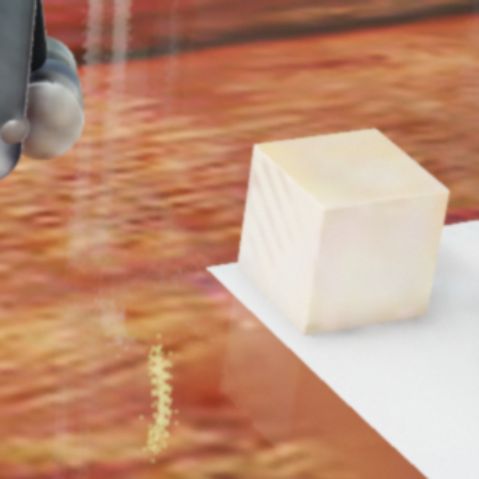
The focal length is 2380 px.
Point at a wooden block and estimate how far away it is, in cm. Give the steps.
Location: (314, 228)
Opposite edges: (329, 332), (356, 130)
Apparent size = sqrt((356 - 329)^2 + (332 - 130)^2) = 204 px
Physical size: about 4.5 cm
Distance from the camera = focal length * physical size / apparent size = 2380 * 4.5 / 204 = 52.5 cm
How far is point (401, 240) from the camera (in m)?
0.486
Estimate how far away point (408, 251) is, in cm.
48.8
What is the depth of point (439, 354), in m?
0.487
